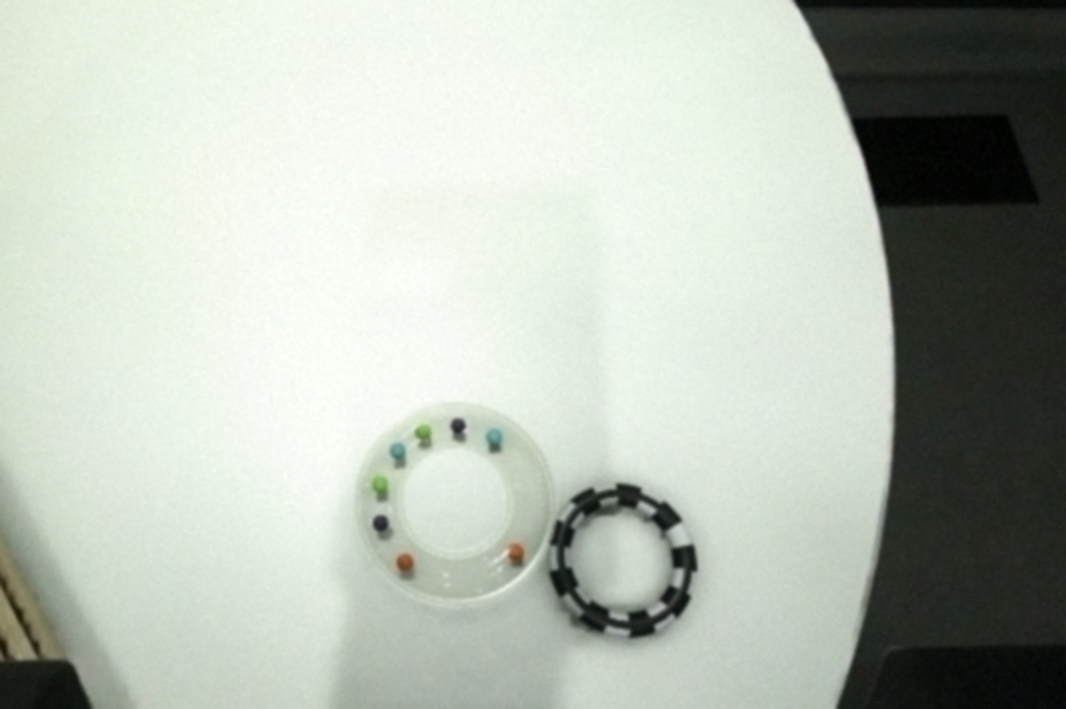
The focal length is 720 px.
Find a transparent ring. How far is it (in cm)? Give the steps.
Location: (478, 436)
Opposite edges: (382, 431), (527, 576)
Size in the image = sqrt((527 - 382)^2 + (576 - 431)^2) = 205 px
Actual size: about 8.1 cm
Distance from the camera = focal length * actual size / size in the image = 720 * 8.1 / 205 = 28.4 cm
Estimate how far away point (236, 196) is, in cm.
36.0
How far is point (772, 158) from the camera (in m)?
0.37
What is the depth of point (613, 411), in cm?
32.1
